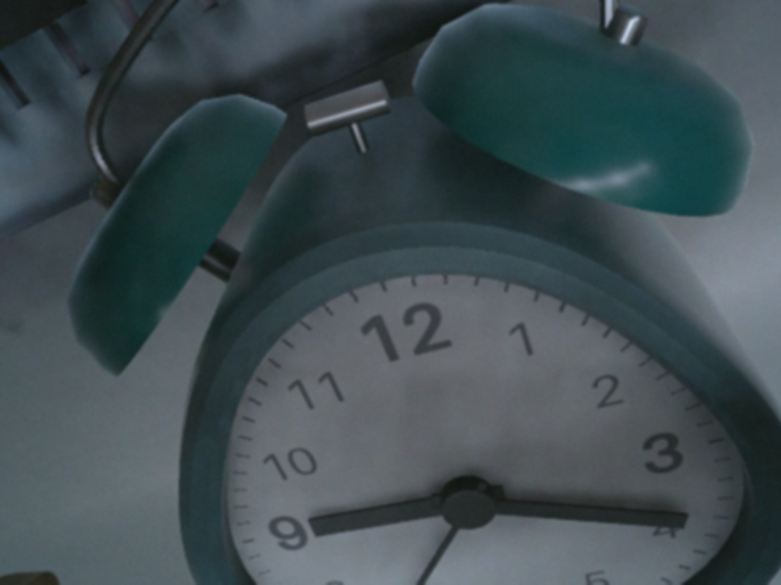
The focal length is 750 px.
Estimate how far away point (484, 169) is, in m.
0.09
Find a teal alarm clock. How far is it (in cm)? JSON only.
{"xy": [576, 403], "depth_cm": 9.3}
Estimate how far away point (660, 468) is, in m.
0.10
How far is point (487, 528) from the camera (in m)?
0.10
